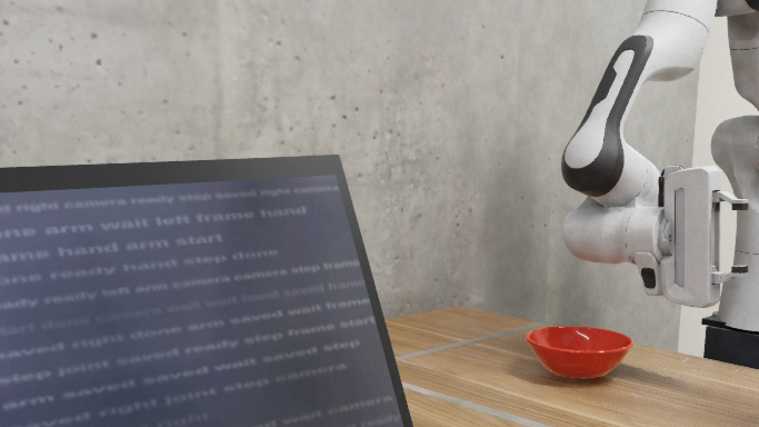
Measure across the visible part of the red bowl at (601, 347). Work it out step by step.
Actual size ≈ 13.7 cm
Edges: (532, 349), (625, 355)
Size in the image = √((625 − 532)² + (355 − 349)²) = 93 px
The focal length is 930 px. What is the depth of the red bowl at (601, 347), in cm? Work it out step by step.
Depth = focal length × actual size / size in the image = 930 × 13.7 / 93 = 137.0 cm
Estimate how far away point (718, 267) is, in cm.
134.2
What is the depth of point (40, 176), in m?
0.592
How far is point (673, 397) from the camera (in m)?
1.315
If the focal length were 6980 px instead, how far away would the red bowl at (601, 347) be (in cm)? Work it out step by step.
Depth = focal length × actual size / size in the image = 6980 × 13.7 / 93 = 1028.2 cm
